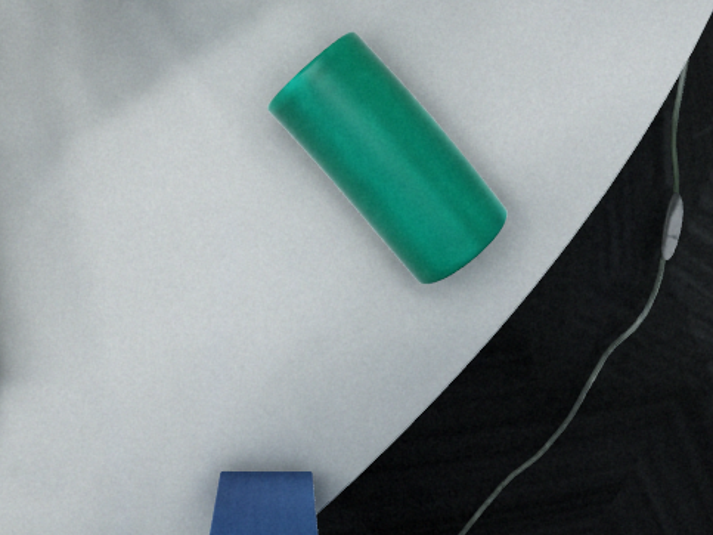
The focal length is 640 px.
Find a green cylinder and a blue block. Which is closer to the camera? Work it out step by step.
Green cylinder: at (417, 155), depth ≈ 14.4 cm
Blue block: at (263, 525), depth ≈ 16.9 cm
Depths: 14.4 < 16.9
Closer to the camera: green cylinder
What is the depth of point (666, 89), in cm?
16.3
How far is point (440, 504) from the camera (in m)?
1.000
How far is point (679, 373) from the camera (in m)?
0.933
